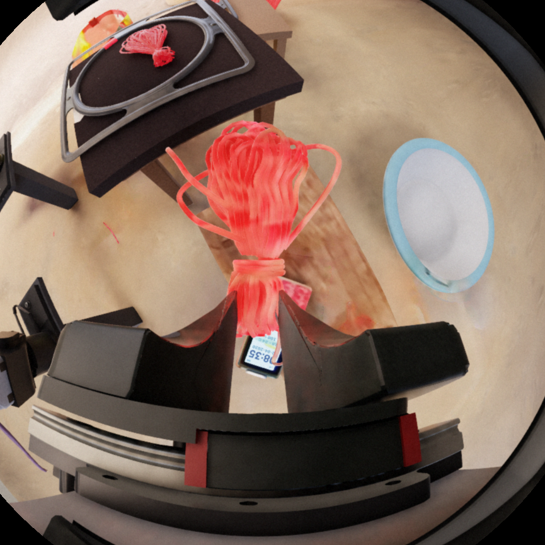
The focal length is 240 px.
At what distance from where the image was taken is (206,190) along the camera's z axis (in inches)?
5.05

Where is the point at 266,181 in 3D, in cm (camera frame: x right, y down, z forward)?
(-0.3, -5.1, 12.8)

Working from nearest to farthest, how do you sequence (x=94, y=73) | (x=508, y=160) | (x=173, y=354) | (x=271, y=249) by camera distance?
(x=173, y=354)
(x=271, y=249)
(x=94, y=73)
(x=508, y=160)

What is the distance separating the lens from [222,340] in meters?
0.094

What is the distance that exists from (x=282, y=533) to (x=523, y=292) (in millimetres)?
1287

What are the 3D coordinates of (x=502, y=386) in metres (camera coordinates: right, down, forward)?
(1.055, 0.521, 0.638)

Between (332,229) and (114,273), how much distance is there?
59.9cm

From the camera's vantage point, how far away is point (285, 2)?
59.6 centimetres

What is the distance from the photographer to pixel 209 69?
0.247 metres

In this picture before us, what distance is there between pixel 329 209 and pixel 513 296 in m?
1.011

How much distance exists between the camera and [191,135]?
26.9 cm

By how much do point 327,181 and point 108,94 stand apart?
21.51 inches

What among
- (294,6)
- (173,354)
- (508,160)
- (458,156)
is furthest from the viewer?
(508,160)

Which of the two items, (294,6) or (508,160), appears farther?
(508,160)

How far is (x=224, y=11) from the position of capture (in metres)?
0.248

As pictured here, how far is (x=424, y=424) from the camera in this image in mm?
617

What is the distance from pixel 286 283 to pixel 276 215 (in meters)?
0.144

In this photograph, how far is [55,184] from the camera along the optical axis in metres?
0.462

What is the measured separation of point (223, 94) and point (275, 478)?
34.9 cm

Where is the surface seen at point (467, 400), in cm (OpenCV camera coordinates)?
(77.7, 50.5, 62.6)

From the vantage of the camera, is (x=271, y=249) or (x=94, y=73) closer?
(x=271, y=249)

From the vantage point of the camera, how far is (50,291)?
22.17 inches
